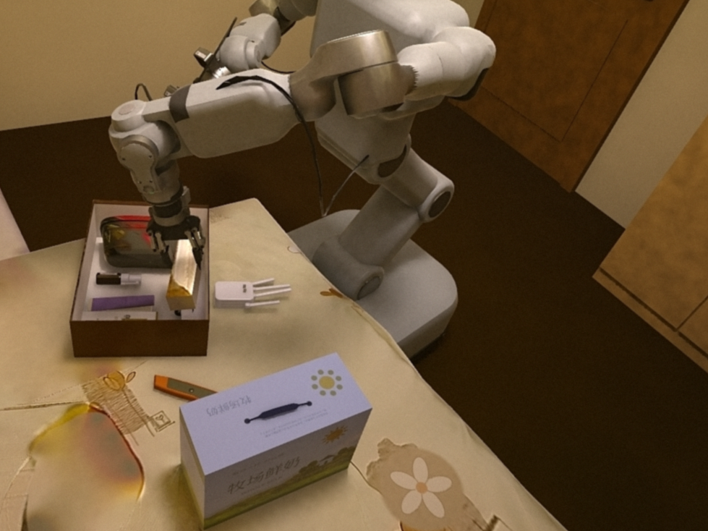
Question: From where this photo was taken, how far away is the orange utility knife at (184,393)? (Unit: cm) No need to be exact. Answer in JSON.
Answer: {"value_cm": 107}

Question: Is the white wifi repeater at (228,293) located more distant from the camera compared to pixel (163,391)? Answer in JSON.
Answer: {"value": true}

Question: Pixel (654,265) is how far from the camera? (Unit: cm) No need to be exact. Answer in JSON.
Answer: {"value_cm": 231}

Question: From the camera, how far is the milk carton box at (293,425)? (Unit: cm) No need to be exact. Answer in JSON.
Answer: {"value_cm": 86}

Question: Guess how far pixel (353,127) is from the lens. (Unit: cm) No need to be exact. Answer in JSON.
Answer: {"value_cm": 128}

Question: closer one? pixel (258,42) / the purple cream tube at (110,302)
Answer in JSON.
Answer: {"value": "purple cream tube at (110,302)"}

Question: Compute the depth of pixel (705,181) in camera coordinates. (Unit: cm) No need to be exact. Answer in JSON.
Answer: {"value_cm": 207}

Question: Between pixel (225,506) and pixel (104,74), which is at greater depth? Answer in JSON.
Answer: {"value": "pixel (104,74)"}

